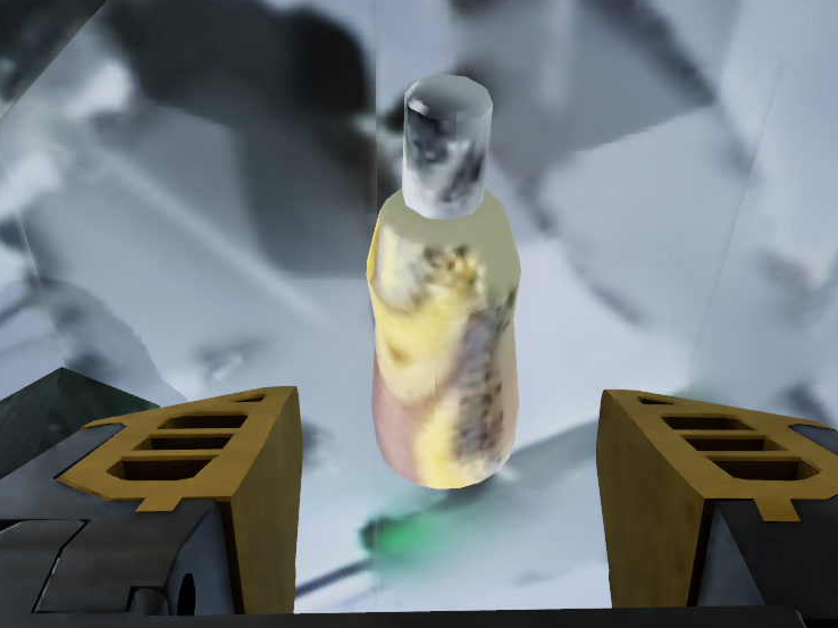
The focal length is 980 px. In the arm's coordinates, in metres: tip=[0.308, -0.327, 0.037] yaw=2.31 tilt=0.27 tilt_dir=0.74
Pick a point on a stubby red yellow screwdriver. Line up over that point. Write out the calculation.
Stubby red yellow screwdriver: at (450, 289)
Spot straight below the gripper: (447, 355)
Offset right in the picture ≈ 0.000 m
Offset up in the picture ≈ 0.015 m
Picture right, in the arm's axes = (cos(yaw), sin(yaw)) = (cos(2.31), sin(2.31)) = (-0.674, 0.739)
Picture up, in the arm's axes = (-sin(yaw), cos(yaw)) = (-0.739, -0.674)
Move = offset right × picture right + offset up × picture up = 0.000 × (-0.674, 0.739) + 0.015 × (-0.739, -0.674) = (-0.011, -0.010) m
Goal = tip + move = (0.308, -0.327) + (-0.011, -0.010) = (0.297, -0.337) m
Length of the move = √((-0.011)² + (-0.010)²) = 0.015 m
Already lined up (within 0.02 m)? 0.015 < 0.02, so yes
